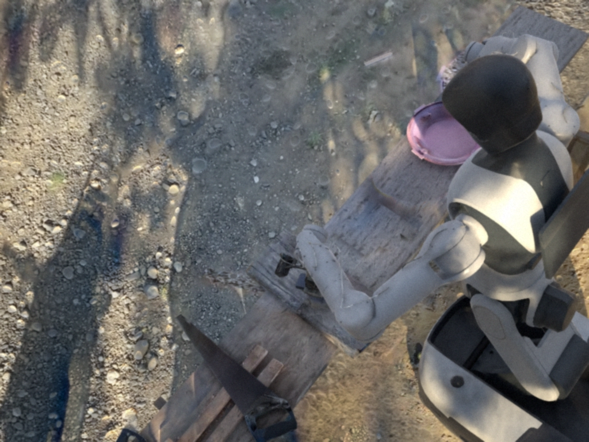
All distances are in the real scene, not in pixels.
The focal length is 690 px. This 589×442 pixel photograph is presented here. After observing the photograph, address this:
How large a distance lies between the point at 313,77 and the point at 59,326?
1.848 meters

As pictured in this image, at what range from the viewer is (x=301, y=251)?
193.1 cm

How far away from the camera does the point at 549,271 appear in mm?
1717

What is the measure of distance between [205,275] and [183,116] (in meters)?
0.986

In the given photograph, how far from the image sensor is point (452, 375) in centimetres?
246.6

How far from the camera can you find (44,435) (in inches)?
115.55

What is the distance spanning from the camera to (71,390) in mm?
3030

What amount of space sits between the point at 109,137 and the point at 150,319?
1131 mm

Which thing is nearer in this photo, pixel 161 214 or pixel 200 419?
pixel 200 419

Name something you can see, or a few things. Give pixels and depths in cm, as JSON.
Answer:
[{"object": "handsaw", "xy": [232, 373], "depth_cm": 214.7}]

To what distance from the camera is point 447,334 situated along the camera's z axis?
269.7 cm

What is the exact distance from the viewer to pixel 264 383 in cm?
211.9

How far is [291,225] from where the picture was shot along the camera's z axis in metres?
3.335

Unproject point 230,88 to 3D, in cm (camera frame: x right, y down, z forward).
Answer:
(-35.5, -73.3, 384.2)

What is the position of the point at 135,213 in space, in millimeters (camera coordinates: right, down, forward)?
(-796, -36, 3479)

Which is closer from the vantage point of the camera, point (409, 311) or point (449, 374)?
point (449, 374)

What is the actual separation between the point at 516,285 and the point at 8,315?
7.766 ft

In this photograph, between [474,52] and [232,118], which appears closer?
[474,52]
